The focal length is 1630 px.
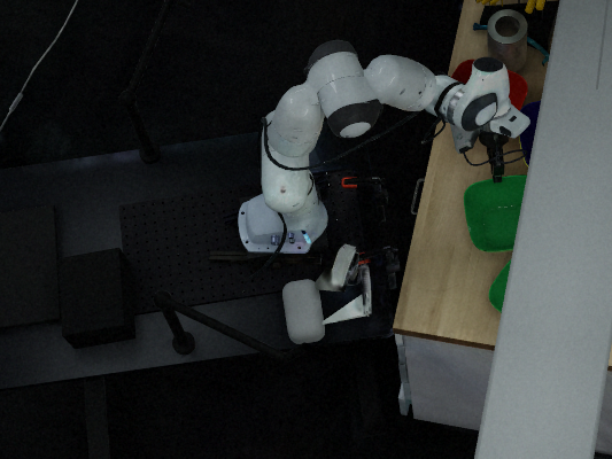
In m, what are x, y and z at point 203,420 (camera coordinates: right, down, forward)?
(-0.304, 0.568, 4.847)

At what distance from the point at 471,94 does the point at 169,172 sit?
90.3cm

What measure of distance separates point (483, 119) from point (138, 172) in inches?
38.67

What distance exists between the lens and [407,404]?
15.162ft

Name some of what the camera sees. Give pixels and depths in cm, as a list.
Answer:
- metal cylinder (502, 22): 414.8 cm
- dark rectangular box (107, 281): 400.0 cm
- dark rectangular slab (20, 262): 414.4 cm
- light gray rounded box (307, 313): 394.6 cm

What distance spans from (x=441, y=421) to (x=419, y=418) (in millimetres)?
64

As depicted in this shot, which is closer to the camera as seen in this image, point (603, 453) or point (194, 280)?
point (194, 280)

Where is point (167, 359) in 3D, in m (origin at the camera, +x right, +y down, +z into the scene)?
(-0.342, 0.321, 4.019)

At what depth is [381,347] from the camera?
4.887 metres

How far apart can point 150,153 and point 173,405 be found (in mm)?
977

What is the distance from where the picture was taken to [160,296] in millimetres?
3738

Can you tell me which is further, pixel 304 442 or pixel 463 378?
pixel 304 442

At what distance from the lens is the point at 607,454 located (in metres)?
4.640

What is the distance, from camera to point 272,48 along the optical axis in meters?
5.360

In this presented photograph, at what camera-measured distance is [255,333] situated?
4025 millimetres

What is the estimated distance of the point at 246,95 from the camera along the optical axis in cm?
529.6

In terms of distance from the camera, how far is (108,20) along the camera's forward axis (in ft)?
17.950
